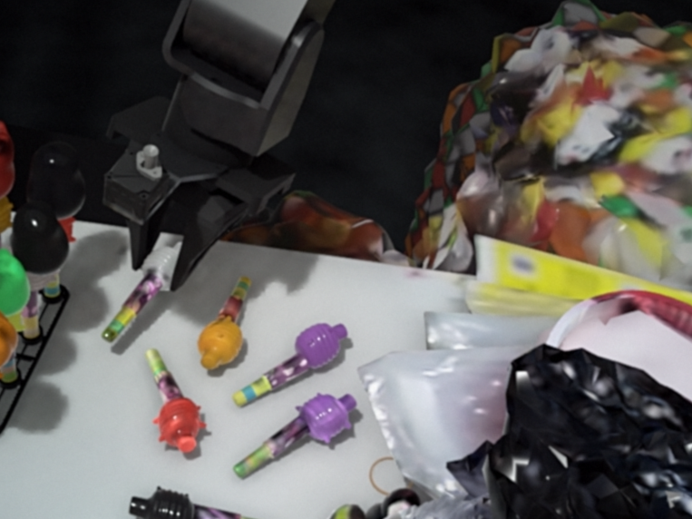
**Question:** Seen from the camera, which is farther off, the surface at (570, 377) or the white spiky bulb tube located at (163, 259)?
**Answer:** white spiky bulb tube located at (163, 259)

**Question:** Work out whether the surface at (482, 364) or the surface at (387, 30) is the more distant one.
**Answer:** surface at (387, 30)

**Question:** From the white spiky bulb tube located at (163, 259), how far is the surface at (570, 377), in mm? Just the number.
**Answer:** 305

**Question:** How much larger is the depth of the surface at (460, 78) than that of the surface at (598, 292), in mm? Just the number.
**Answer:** 1381

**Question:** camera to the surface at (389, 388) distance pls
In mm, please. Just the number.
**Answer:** 664

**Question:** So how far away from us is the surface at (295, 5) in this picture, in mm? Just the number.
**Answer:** 605

